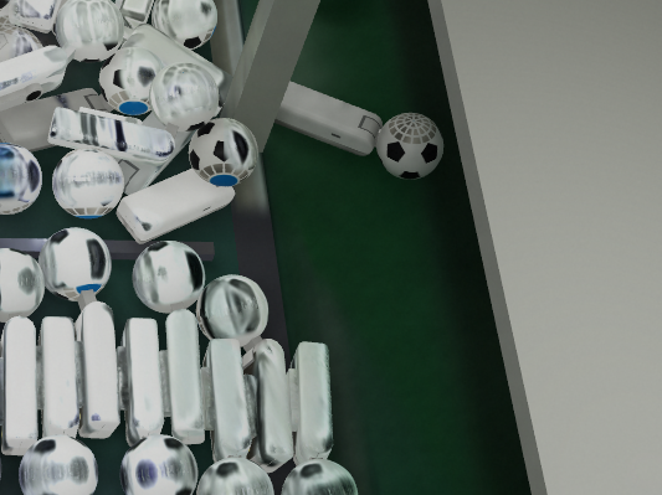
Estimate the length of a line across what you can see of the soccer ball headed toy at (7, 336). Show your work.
Real size ≈ 17.6 cm
Endpoints: (7, 248), (7, 454)
Size in the image = 454 - 248 = 206 px
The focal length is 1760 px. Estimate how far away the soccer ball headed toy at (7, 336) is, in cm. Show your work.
Distance = focal length * real size / size in the image = 1760 * 17.6 / 206 = 150.4 cm
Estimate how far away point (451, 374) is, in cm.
159.6
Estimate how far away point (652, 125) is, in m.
1.11
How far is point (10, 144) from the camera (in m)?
1.55
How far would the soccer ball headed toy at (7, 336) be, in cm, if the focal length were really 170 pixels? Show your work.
Distance = focal length * real size / size in the image = 170 * 17.6 / 206 = 14.5 cm
